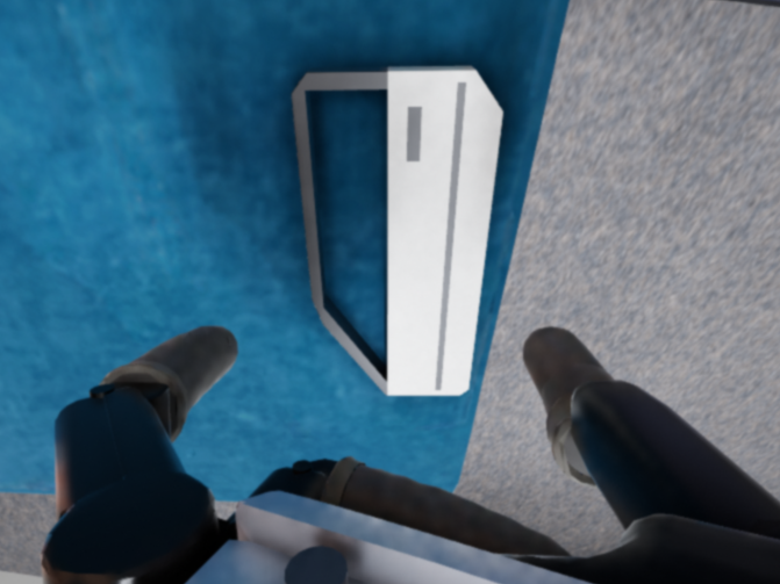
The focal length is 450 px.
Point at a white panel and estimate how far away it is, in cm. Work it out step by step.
Location: (421, 161)
Edges: (304, 230), (487, 230)
Span in pixels = 487 - 304 = 183 px
True span: about 7.5 cm
Depth = focal length * true span / span in pixels = 450 * 7.5 / 183 = 18.4 cm
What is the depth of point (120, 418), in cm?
8.0
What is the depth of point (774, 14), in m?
0.784
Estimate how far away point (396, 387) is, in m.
0.228
